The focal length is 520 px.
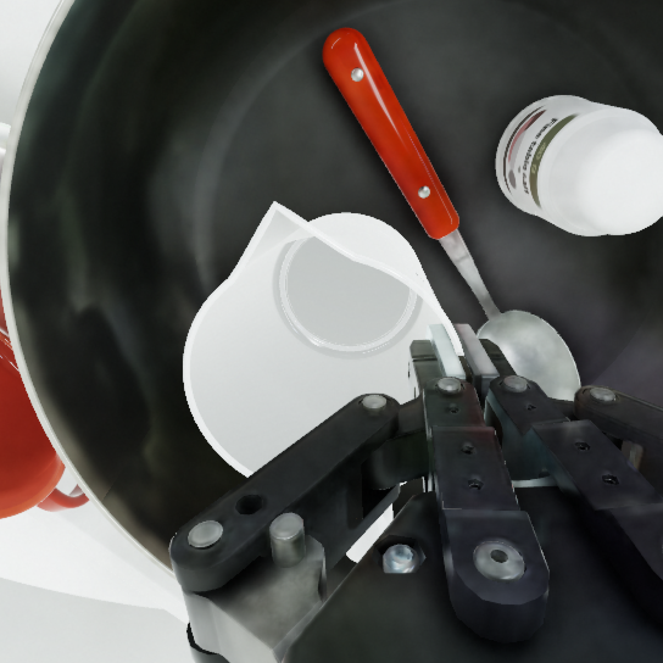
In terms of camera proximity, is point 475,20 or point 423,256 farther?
point 423,256

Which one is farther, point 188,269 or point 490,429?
point 188,269

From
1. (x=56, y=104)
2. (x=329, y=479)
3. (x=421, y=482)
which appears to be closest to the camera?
(x=329, y=479)

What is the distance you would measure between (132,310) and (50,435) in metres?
0.064

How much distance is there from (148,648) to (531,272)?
1.730 feet

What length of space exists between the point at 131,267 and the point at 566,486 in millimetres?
172

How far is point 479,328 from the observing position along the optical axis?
24.2cm

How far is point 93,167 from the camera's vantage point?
16.1 cm

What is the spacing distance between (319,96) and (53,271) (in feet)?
0.390

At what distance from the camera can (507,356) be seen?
0.241 m

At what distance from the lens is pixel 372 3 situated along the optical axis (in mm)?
192

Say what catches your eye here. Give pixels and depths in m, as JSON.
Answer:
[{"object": "white bottle", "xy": [628, 179], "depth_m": 0.144}, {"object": "spoon", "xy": [549, 351], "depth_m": 0.234}]

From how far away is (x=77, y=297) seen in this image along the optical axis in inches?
6.63

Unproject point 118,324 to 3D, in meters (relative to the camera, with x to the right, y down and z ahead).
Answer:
(-0.077, -0.003, 0.194)

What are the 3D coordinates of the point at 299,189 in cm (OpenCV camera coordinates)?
(-1.3, -6.0, 22.2)

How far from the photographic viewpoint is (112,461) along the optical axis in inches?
6.88

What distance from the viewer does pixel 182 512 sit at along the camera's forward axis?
0.192 metres

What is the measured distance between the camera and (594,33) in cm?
19.0
